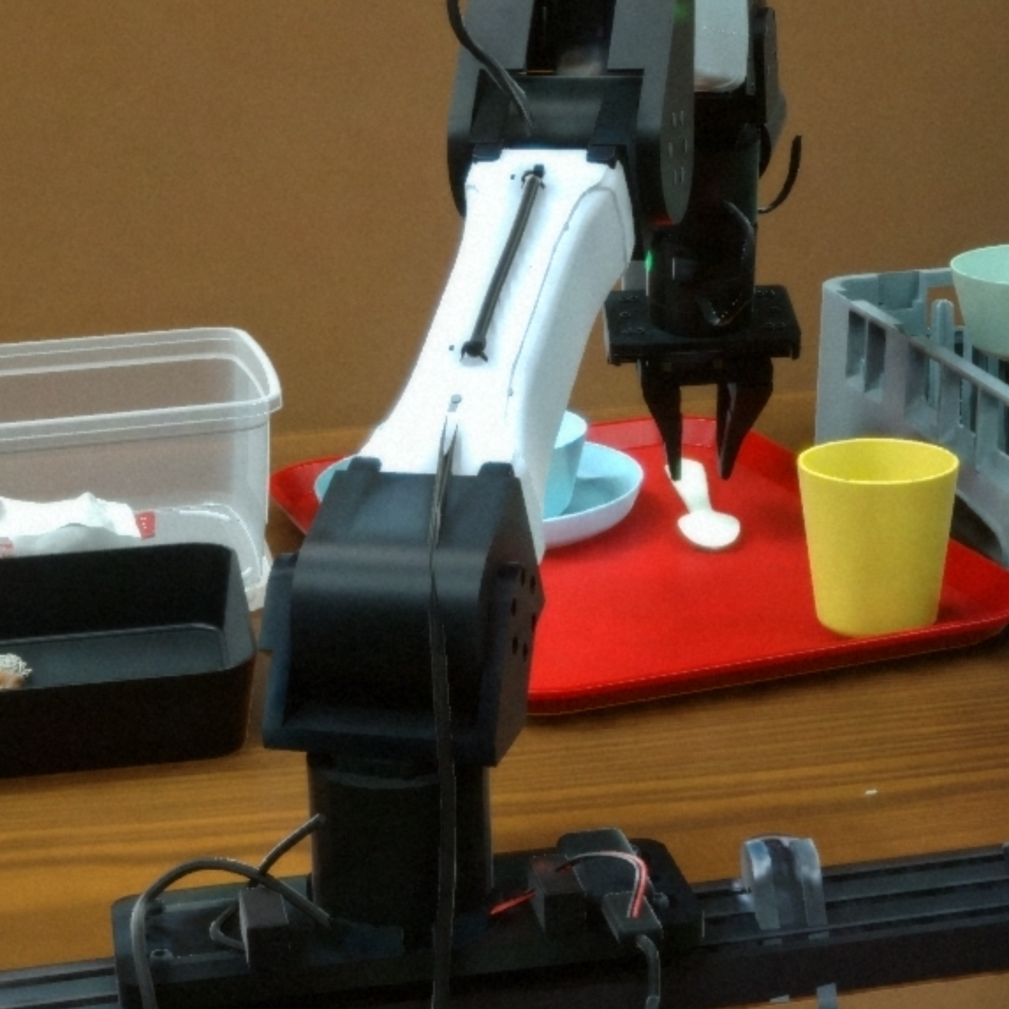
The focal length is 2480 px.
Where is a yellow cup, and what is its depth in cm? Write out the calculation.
Pixel: (900, 550)
Edge pixels: (808, 544), (949, 527)
Span in pixels = √((949 − 808)² + (544 − 527)²) = 142 px
Real span ≈ 6.7 cm
Distance = focal length × real span / span in pixels = 2480 × 6.7 / 142 = 117.0 cm
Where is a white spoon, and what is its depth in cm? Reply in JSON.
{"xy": [698, 522], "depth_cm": 136.5}
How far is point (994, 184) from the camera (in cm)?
167.1
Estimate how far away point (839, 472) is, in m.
1.223
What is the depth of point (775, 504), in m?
1.409
